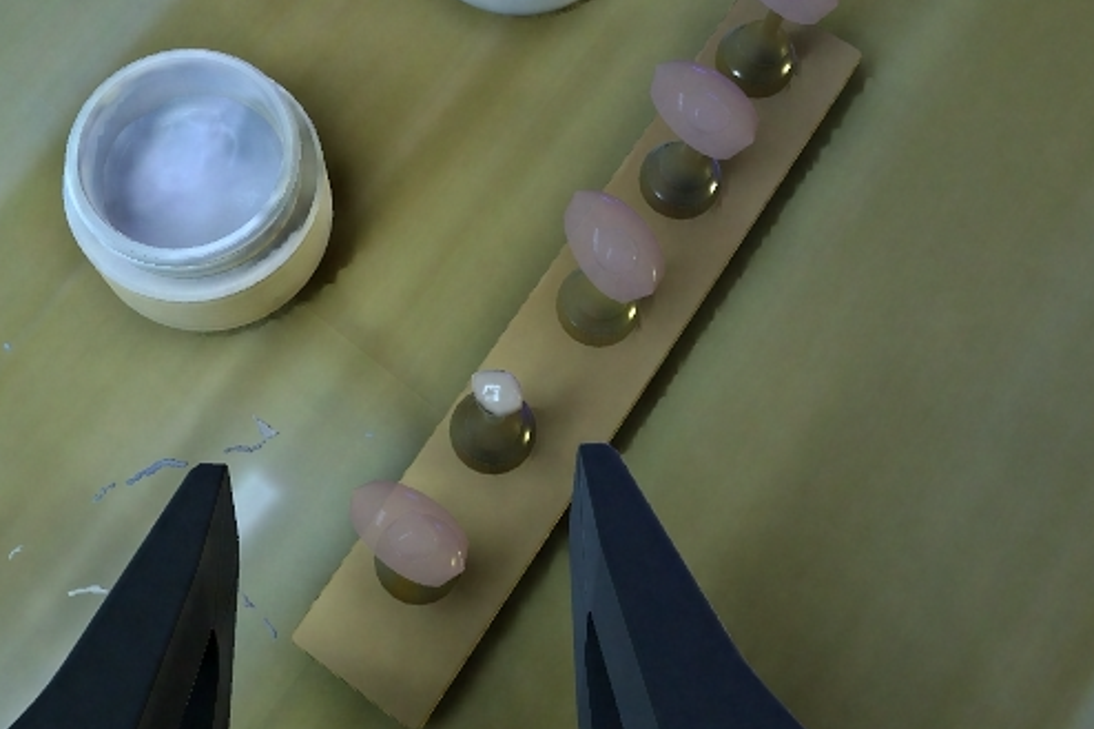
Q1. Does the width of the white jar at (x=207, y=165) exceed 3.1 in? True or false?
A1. False.

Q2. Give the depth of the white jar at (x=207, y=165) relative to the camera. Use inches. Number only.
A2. 7

